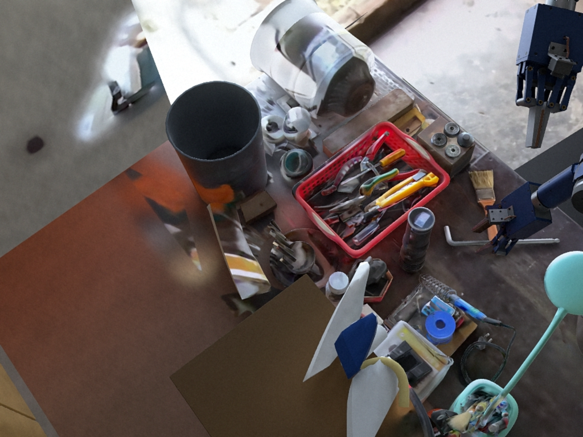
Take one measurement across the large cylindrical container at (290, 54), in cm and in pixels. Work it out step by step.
Actual span ≈ 30.3 cm
Opposite edges: (264, 17), (366, 104)
Span in pixels = √((366 − 264)² + (104 − 17)²) = 134 px
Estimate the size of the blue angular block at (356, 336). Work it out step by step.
Actual span ≈ 8.8 cm
Opposite edges: (342, 366), (367, 315)
Span in pixels = √((367 − 342)² + (366 − 315)²) = 57 px
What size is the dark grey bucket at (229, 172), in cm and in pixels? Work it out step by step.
Actual span ≈ 27.0 cm
Opposite edges: (194, 85), (254, 196)
Span in pixels = √((254 − 194)² + (196 − 85)²) = 126 px
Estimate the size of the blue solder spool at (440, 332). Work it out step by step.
Actual span ≈ 7.0 cm
Opposite edges: (440, 310), (440, 345)
Span in pixels = 345 − 310 = 35 px
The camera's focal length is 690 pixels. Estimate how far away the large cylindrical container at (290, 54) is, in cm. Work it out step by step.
Depth = focal length × actual span ÷ span in pixels = 690 × 30.3 ÷ 134 = 156.0 cm
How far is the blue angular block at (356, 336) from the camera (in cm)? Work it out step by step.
Depth = focal length × actual span ÷ span in pixels = 690 × 8.8 ÷ 57 = 106.5 cm
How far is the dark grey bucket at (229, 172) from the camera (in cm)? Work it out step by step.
Depth = focal length × actual span ÷ span in pixels = 690 × 27.0 ÷ 126 = 147.9 cm
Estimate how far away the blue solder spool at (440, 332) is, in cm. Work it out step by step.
Depth = focal length × actual span ÷ span in pixels = 690 × 7.0 ÷ 35 = 138.0 cm
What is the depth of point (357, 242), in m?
1.454
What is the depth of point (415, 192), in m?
1.477
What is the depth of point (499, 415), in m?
1.240
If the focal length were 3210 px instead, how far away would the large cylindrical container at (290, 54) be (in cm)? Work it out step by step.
Depth = focal length × actual span ÷ span in pixels = 3210 × 30.3 ÷ 134 = 725.8 cm
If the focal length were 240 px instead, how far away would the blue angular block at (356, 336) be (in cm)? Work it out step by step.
Depth = focal length × actual span ÷ span in pixels = 240 × 8.8 ÷ 57 = 37.1 cm
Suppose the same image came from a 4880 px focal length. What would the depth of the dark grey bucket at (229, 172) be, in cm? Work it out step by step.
Depth = focal length × actual span ÷ span in pixels = 4880 × 27.0 ÷ 126 = 1045.7 cm
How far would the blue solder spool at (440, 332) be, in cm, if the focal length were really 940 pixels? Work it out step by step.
Depth = focal length × actual span ÷ span in pixels = 940 × 7.0 ÷ 35 = 188.0 cm
